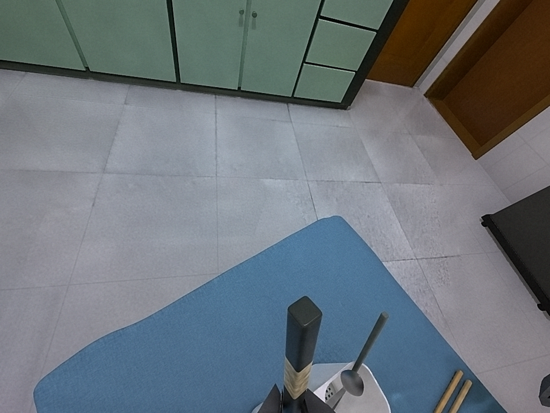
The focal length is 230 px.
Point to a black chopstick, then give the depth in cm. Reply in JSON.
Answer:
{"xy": [298, 321], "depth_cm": 5.0}

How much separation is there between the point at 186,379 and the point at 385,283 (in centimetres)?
42.3

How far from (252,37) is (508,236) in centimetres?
185.9

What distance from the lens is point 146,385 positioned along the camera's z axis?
33.0 centimetres

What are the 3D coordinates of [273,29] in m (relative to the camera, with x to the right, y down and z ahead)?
(-0.010, -0.971, 1.268)

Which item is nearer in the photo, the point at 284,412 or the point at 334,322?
the point at 284,412

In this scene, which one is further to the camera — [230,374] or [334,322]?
[334,322]

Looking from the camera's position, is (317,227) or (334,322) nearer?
(334,322)

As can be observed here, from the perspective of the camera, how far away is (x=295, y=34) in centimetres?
130.3

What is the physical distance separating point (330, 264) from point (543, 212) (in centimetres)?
146.4

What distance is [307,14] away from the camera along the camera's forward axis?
1.23m

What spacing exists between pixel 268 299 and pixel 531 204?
163.3cm

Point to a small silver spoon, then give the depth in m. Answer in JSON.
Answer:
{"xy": [347, 379], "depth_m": 0.272}

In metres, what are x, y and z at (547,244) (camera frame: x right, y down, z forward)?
(1.407, 0.195, 1.192)

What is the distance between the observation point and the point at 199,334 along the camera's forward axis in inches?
14.82

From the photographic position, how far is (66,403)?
0.30 meters

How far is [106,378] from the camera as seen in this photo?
324 millimetres

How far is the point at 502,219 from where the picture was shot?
137.5cm

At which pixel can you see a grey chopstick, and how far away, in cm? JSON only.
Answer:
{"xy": [358, 362], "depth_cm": 28.5}

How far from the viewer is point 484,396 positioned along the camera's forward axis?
43.4 centimetres

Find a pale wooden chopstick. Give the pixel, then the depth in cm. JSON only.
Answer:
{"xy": [455, 405], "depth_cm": 40.4}
